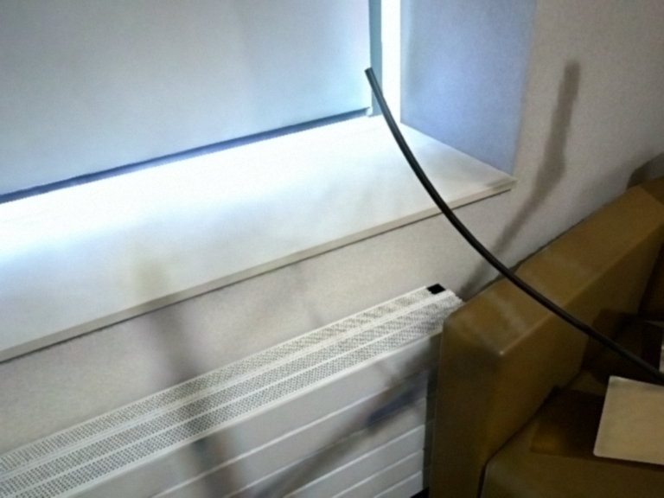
Measured from the camera, the surface at (x=645, y=404) is 64 cm away.
The depth at the surface at (x=450, y=118) is 97 cm.
Measured from the camera, the surface at (x=445, y=11) sits behind the surface at (x=340, y=392) by 16 cm.
The range from the camera to the surface at (x=469, y=176) is 86 cm.
Comparing the surface at (x=38, y=14) and the surface at (x=47, y=359), the smaller distance from the camera belongs to the surface at (x=47, y=359).
Taking depth into account, the surface at (x=469, y=176) and the surface at (x=47, y=359) are 72 cm apart.
The straight-line distance between the surface at (x=38, y=14) and the surface at (x=645, y=404) is 106 cm.
